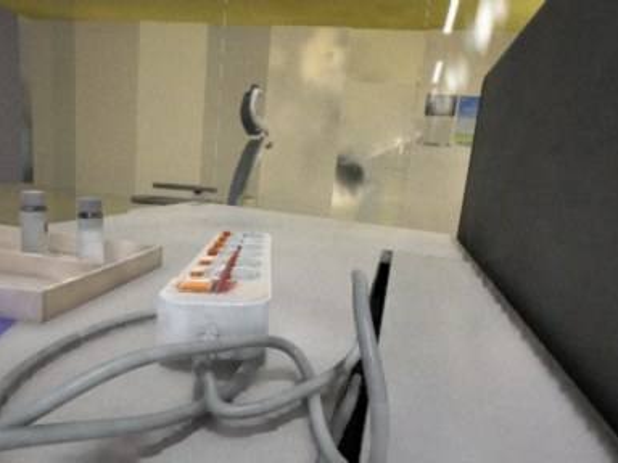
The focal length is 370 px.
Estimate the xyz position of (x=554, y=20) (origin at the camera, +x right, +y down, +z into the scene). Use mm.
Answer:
(300, -258, 448)

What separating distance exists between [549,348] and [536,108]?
0.991 ft

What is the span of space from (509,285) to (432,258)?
192mm

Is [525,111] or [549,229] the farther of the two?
[525,111]

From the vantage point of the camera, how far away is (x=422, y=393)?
24.5cm

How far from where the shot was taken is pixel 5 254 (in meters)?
0.38

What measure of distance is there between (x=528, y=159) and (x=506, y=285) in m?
0.17

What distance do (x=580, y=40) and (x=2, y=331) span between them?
562mm

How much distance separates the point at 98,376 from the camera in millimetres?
152

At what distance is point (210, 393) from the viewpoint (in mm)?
193

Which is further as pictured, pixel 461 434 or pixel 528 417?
pixel 528 417

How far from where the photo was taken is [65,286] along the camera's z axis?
12.17 inches

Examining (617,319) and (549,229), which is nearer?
(617,319)

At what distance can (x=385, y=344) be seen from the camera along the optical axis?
1.017 feet

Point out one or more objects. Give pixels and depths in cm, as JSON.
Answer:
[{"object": "small bottle", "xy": [89, 245], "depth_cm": 40.7}, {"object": "power strip cord", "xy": [13, 433], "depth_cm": 13.7}, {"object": "chair", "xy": [237, 190], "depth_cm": 191.1}]

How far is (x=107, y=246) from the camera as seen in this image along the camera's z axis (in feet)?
1.52

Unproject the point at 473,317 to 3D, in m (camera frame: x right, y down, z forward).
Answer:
(0.175, 0.091, 0.391)

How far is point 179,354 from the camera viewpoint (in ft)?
0.59
